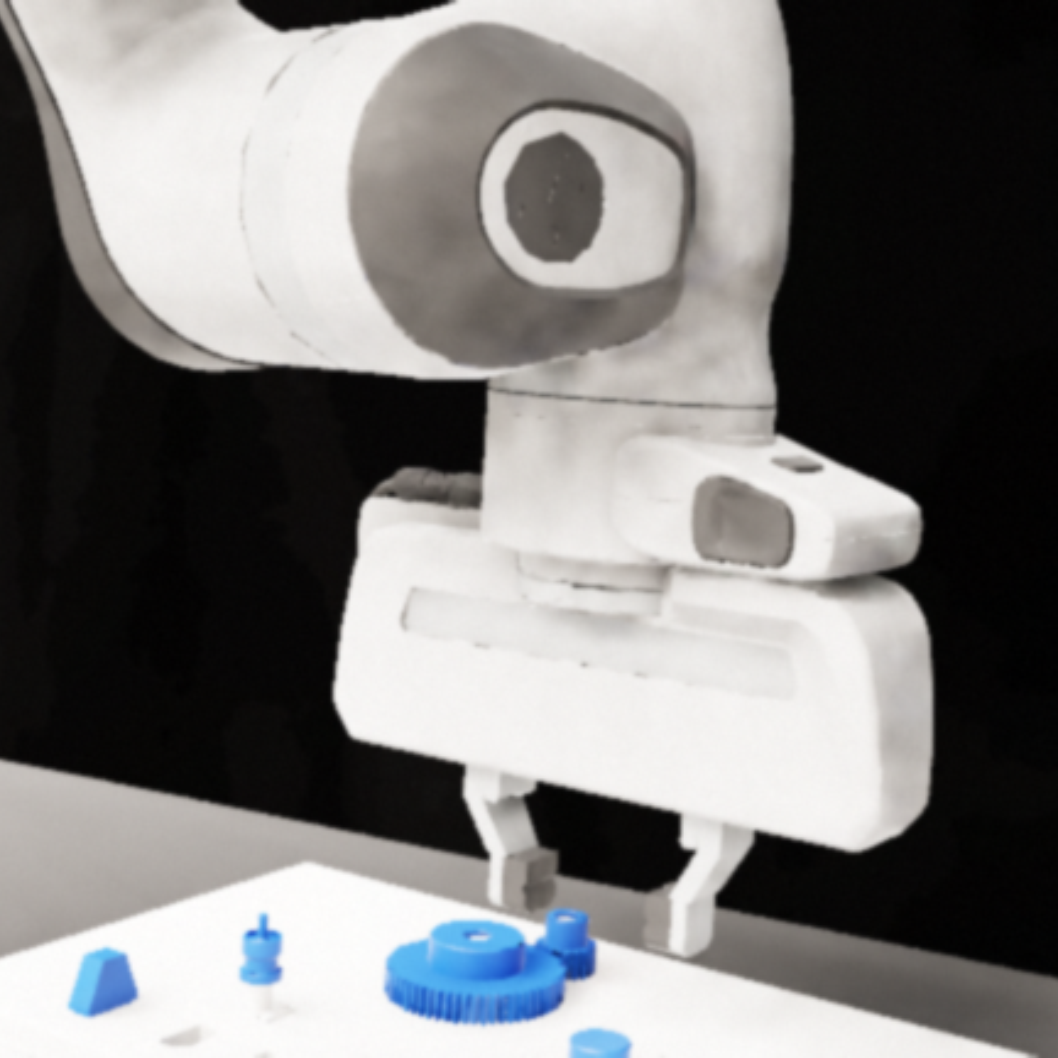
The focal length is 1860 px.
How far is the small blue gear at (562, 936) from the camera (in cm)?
65.5
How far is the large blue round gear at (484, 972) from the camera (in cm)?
63.7
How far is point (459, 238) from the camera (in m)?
0.454
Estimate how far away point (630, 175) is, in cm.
48.2
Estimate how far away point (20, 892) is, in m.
0.743
